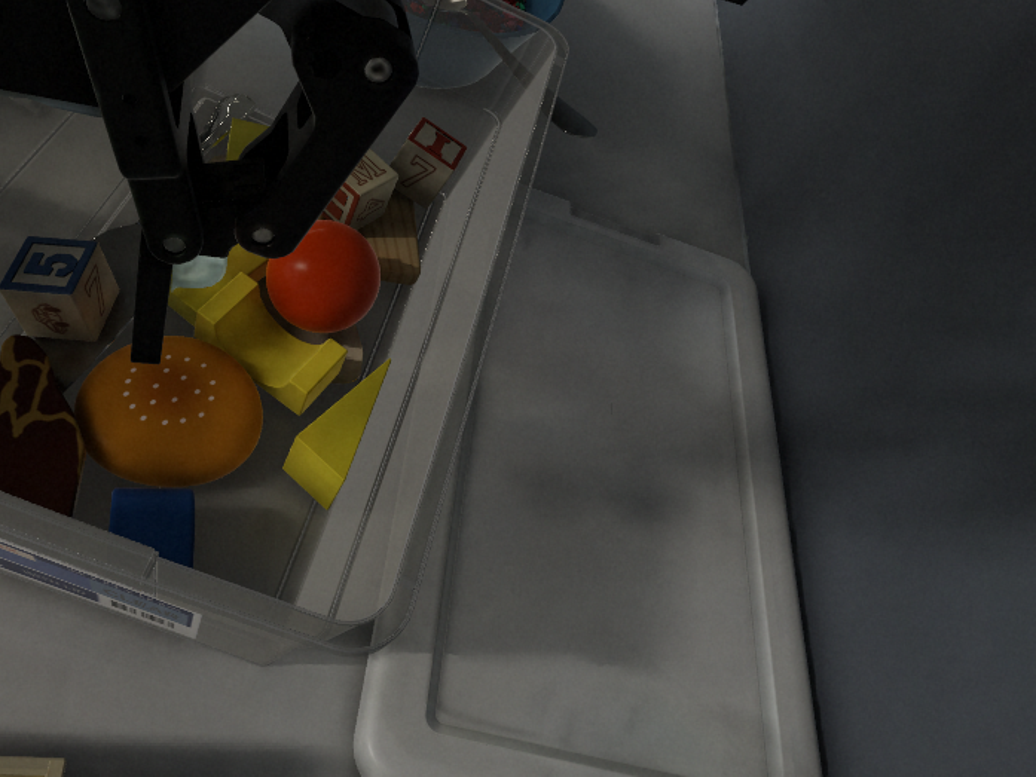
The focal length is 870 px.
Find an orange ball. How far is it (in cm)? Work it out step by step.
Position in the image: (312, 300)
Endpoints: (282, 315), (370, 244)
Apparent size = sqrt((370 - 282)**2 + (315 - 244)**2) = 113 px
Physical size ~ 5.0 cm
Depth = focal length * physical size / apparent size = 870 * 5.0 / 113 = 38.5 cm
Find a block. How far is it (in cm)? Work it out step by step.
Position in the image: (82, 297)
Endpoints: (0, 283), (118, 293)
Apparent size = sqrt((118 - 0)**2 + (293 - 283)**2) = 118 px
Physical size ~ 4.7 cm
Depth = focal length * physical size / apparent size = 870 * 4.7 / 118 = 34.7 cm
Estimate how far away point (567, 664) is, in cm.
35.6
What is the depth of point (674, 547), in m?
0.408
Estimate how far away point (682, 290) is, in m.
0.517
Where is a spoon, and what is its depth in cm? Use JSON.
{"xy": [568, 119], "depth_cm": 45.0}
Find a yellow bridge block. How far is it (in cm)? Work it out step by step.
Position in the image: (295, 373)
Endpoints: (212, 298), (326, 386)
Apparent size = sqrt((326 - 212)**2 + (386 - 298)**2) = 144 px
Physical size ~ 6.2 cm
Depth = focal length * physical size / apparent size = 870 * 6.2 / 144 = 37.5 cm
